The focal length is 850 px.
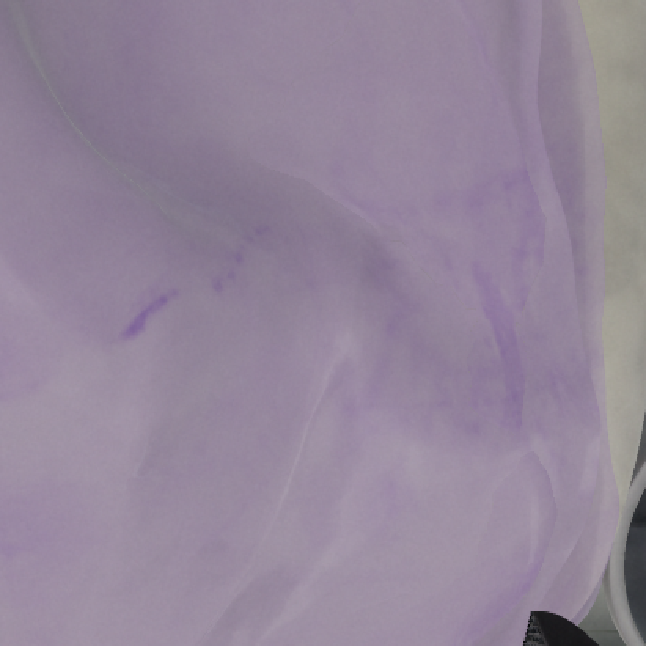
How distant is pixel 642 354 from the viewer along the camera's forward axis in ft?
0.834

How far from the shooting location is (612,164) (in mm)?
238

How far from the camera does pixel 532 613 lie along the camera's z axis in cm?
13.1

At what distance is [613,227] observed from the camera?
0.790ft

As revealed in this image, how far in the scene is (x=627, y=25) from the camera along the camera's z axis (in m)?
0.233

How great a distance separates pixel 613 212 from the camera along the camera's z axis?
0.240 metres

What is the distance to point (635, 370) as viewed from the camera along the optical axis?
25.3 centimetres

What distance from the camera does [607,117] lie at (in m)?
0.235

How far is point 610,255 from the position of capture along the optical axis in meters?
0.242
